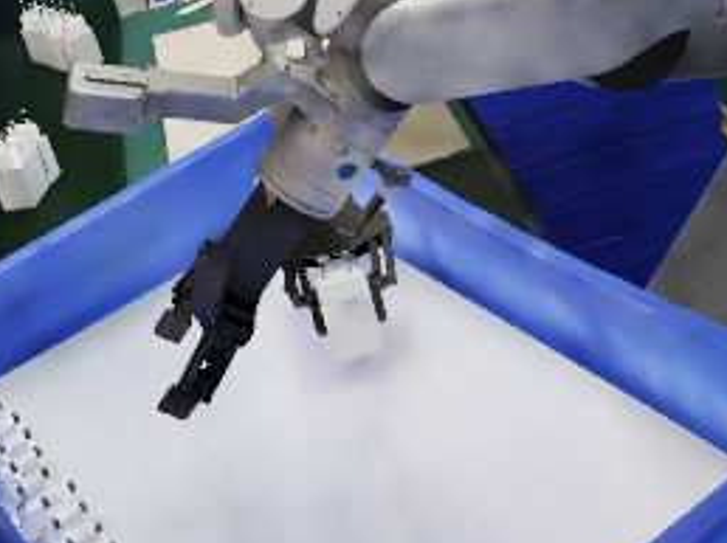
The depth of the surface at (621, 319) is 842 mm.
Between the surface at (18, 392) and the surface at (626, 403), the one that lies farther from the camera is the surface at (18, 392).
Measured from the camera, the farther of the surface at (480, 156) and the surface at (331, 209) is the surface at (480, 156).
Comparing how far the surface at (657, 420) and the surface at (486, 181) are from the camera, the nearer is the surface at (657, 420).
